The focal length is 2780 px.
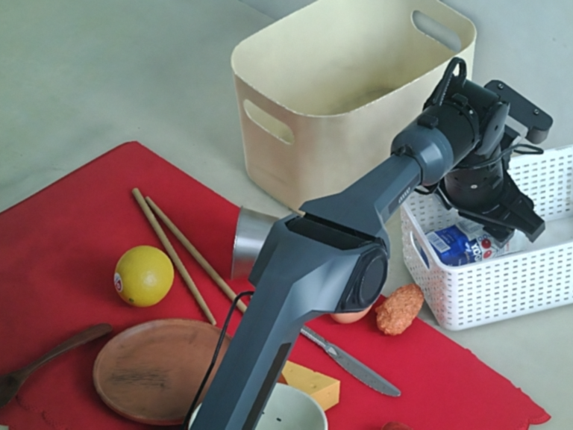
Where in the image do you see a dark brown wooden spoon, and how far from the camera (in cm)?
[7,388], 270.1 cm

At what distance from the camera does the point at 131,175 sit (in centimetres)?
297.2

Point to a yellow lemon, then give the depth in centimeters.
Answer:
(148, 283), 276.6 centimeters

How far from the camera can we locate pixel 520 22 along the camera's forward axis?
2.890 meters

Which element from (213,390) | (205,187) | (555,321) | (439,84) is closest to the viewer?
(213,390)

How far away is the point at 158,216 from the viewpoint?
2917mm

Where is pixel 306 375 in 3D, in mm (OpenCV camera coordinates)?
(19, 154, 2662)

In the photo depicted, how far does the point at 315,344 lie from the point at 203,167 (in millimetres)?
321

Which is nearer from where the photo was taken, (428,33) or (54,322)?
(54,322)

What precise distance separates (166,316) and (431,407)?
0.979 ft

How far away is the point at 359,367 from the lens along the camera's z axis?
271.1cm

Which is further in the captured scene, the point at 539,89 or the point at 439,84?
the point at 539,89

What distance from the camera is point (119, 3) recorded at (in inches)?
127.51

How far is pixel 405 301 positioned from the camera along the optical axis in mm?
2749

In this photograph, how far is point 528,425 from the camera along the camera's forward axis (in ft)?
8.686

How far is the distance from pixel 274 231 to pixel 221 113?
0.659m

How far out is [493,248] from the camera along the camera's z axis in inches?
110.55

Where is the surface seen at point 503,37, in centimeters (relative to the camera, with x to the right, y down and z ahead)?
(22.9, -18.6, 292.1)

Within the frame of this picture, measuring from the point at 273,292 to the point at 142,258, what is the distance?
43.5 centimetres

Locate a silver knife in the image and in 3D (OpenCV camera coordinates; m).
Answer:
[368,377], at (0.080, 0.158, 2.701)

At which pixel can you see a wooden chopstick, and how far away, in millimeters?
[187, 279], 2821 millimeters
